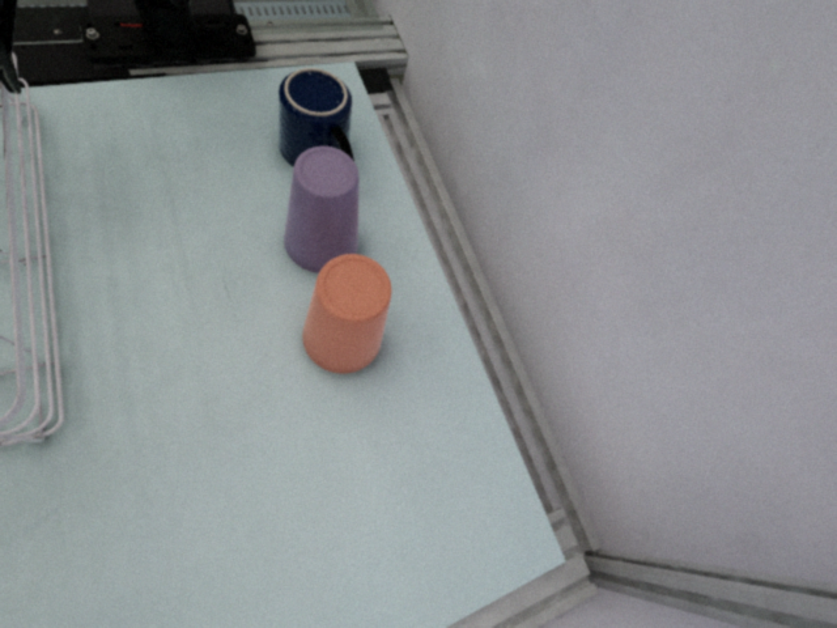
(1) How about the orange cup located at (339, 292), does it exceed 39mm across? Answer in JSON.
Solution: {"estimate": true}
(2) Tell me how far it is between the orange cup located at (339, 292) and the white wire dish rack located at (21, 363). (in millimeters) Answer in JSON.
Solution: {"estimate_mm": 234}
